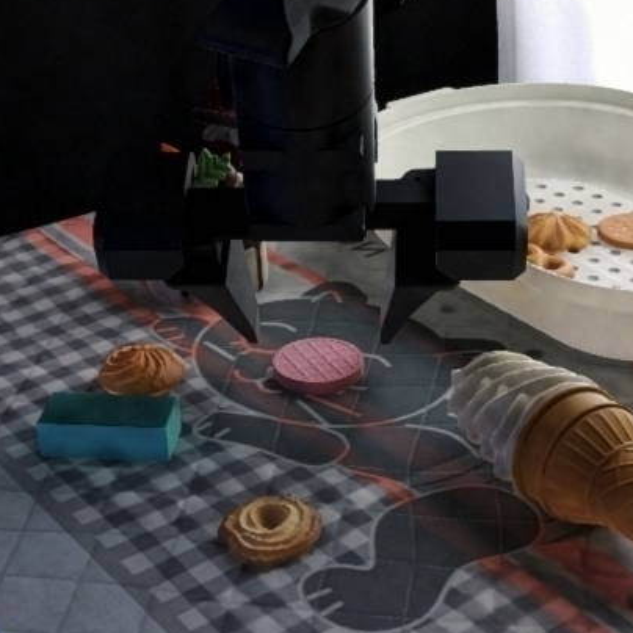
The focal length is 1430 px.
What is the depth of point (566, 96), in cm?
90.3
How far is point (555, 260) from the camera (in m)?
0.775
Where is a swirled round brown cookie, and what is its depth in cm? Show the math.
Pixel: (146, 364)
Edge pixels: (102, 367), (184, 371)
Size in the image = √((184 − 102)² + (371 − 367)²) = 82 px
True size ≈ 4.0 cm
Depth = focal length × true size ÷ size in the image = 1430 × 4.0 ÷ 82 = 69.8 cm
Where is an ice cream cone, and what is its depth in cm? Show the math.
Pixel: (553, 442)
Edge pixels: (534, 504), (612, 399)
Size in the image = √((612 − 534)² + (504 − 399)²) = 131 px
True size ≈ 5.5 cm
Depth = focal length × true size ÷ size in the image = 1430 × 5.5 ÷ 131 = 60.0 cm
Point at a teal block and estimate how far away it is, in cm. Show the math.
Pixel: (96, 417)
Edge pixels: (36, 423), (179, 429)
Size in the image = √((179 − 36)² + (429 − 423)²) = 143 px
True size ≈ 6.4 cm
Depth = focal length × true size ÷ size in the image = 1430 × 6.4 ÷ 143 = 64.0 cm
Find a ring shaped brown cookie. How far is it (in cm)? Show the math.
Pixel: (274, 533)
Edge pixels: (221, 535), (320, 525)
Size in the image = √((320 − 221)² + (535 − 525)²) = 100 px
True size ≈ 4.1 cm
Depth = focal length × true size ÷ size in the image = 1430 × 4.1 ÷ 100 = 58.6 cm
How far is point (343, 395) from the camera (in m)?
0.683
